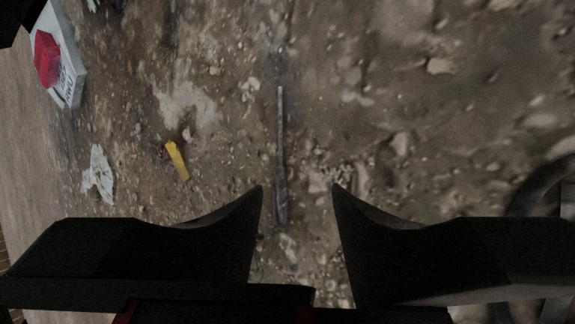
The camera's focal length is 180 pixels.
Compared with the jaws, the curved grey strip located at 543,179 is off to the right.
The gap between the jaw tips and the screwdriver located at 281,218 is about 19.3 centimetres.
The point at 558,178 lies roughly 26.4 centimetres from the fingertips.
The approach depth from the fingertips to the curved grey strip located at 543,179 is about 3.2 centimetres.
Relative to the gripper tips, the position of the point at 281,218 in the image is lower.
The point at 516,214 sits 24.7 centimetres from the gripper's fingertips.
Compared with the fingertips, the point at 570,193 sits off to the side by 26.9 centimetres to the right.
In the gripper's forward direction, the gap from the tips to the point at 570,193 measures 1.9 centimetres.
